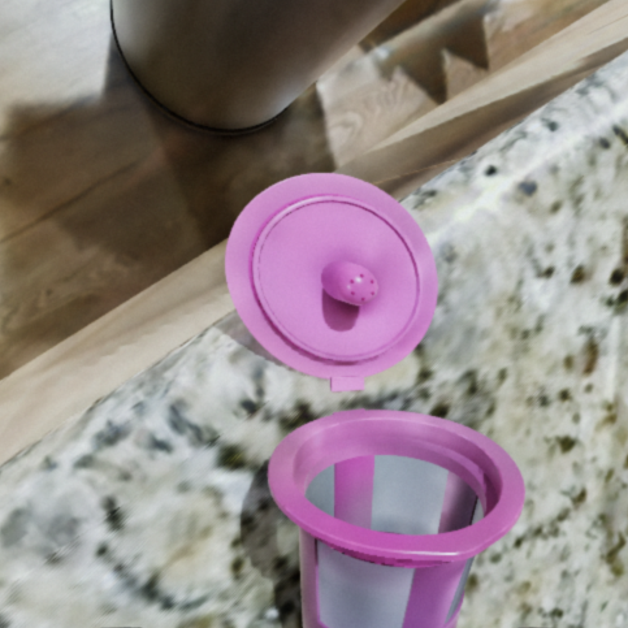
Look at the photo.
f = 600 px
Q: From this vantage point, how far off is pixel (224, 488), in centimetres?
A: ~13.9 cm
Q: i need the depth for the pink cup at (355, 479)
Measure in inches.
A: ~5.6 in
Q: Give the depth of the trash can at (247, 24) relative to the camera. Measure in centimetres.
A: ~52.9 cm
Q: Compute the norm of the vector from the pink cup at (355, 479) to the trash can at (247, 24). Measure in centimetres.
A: ~48.4 cm
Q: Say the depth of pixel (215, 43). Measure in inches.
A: ~23.6 in
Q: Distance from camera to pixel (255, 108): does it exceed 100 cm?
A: no
